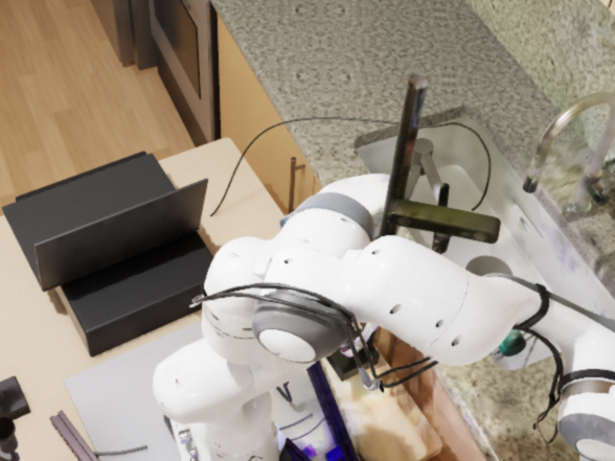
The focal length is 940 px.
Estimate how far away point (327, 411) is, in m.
1.748
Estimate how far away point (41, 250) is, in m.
1.641
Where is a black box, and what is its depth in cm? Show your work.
Pixel: (138, 217)
Edges: (22, 249), (175, 188)
Apparent span = sqrt((175 - 22)^2 + (249 - 188)^2) = 165 px
Actual span: about 32.8 cm
Distance = focal length * actual span / apparent span = 940 * 32.8 / 165 = 186.9 cm
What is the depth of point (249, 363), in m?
1.270
